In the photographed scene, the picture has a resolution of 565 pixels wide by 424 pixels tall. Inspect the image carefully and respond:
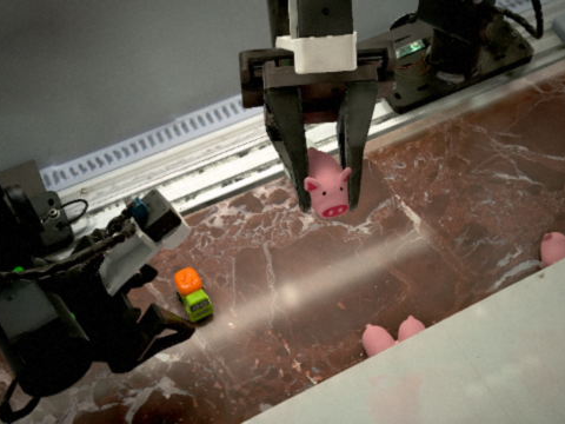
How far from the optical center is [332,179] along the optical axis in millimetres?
539

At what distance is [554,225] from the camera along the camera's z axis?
937mm

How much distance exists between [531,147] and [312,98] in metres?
0.503

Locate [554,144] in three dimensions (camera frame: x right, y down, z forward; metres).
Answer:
(0.324, -0.080, 1.000)

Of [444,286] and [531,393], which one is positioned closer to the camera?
[531,393]

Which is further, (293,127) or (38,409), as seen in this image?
(38,409)

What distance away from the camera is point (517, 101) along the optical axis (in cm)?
103.7

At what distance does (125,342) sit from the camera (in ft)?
2.407

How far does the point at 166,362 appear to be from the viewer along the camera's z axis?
85.8 cm

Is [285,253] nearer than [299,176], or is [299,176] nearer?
[299,176]

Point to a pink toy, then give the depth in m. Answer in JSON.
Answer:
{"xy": [324, 187], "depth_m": 0.537}

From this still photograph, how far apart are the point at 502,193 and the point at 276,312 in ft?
0.977

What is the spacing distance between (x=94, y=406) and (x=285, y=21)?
462 millimetres

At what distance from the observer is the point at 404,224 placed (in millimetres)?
943

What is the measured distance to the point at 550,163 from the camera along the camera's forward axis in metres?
0.985

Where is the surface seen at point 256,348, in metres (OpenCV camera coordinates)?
(-0.027, 0.140, 0.864)

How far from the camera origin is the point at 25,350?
59.8 cm

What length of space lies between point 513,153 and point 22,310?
615 mm
